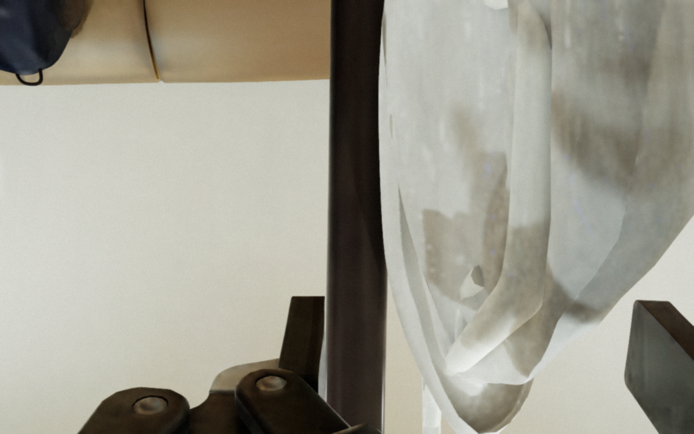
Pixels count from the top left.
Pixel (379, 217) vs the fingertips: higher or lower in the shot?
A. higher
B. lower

A. higher

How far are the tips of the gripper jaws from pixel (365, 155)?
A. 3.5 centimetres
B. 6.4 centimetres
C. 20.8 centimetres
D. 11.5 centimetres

B. 6.4 centimetres

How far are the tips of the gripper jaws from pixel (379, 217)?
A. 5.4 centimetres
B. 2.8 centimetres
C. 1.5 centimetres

A. 5.4 centimetres

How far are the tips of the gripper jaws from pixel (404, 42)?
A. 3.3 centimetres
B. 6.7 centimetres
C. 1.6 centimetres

B. 6.7 centimetres

